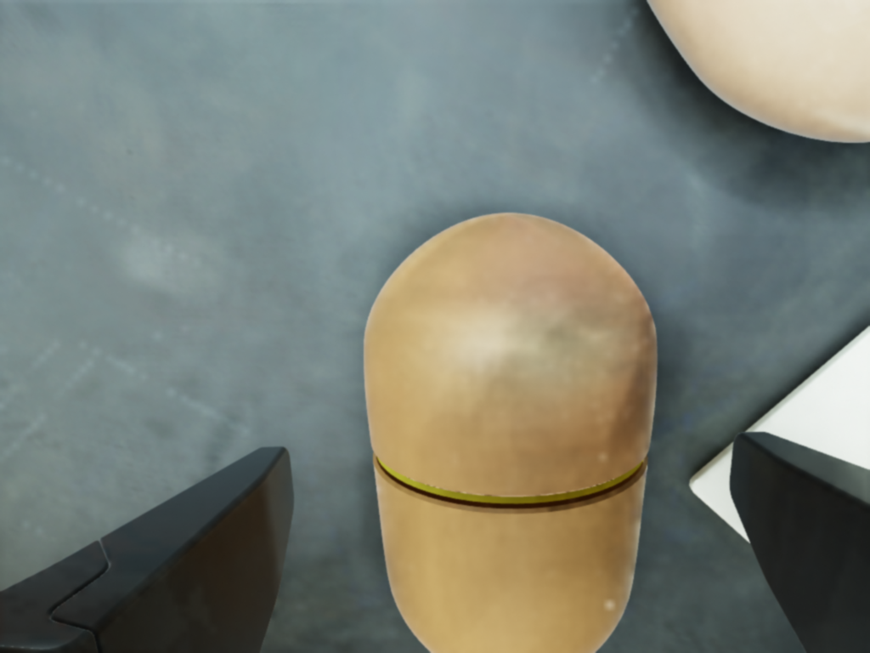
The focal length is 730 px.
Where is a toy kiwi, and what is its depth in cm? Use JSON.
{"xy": [564, 341], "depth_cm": 8.9}
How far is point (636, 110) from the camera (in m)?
0.121
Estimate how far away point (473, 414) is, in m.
0.090
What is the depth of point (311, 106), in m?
0.120
